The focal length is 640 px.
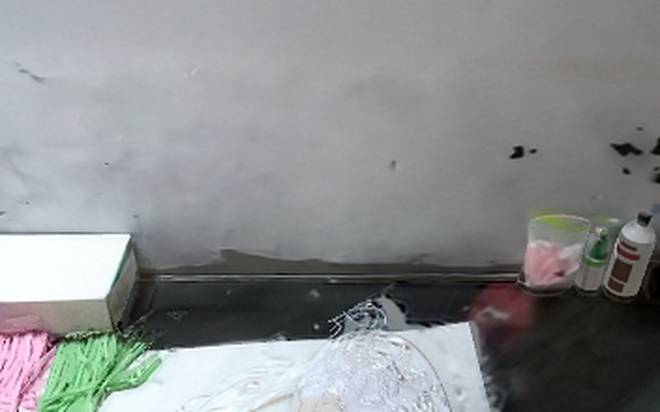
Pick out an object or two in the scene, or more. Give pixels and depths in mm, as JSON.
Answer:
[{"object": "white box", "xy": [30, 274], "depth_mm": 1533}, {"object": "white bottle", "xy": [625, 287], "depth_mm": 1560}]

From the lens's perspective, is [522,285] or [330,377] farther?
[522,285]

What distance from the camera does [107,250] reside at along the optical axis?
62.73 inches

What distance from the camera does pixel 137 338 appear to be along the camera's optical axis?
1.535 metres

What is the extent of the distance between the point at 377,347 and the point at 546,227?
0.487 meters

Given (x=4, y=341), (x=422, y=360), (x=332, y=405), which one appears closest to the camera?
(x=332, y=405)

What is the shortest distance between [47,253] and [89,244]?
0.093 metres

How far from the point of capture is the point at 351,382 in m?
1.362

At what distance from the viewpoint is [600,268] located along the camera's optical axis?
1.557m

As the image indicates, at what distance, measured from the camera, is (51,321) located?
1.502 meters

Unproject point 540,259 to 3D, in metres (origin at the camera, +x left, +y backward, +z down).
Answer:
(-0.518, -1.543, 0.131)

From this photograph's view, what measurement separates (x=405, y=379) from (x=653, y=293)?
0.695m

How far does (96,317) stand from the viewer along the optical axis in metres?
1.498

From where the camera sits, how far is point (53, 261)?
61.70 inches

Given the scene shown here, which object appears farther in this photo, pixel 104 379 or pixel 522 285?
pixel 522 285

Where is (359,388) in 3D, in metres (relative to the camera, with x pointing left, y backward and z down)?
(-0.063, -1.349, 0.379)

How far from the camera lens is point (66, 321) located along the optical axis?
4.931ft

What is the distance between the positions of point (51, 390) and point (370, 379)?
2.209 feet
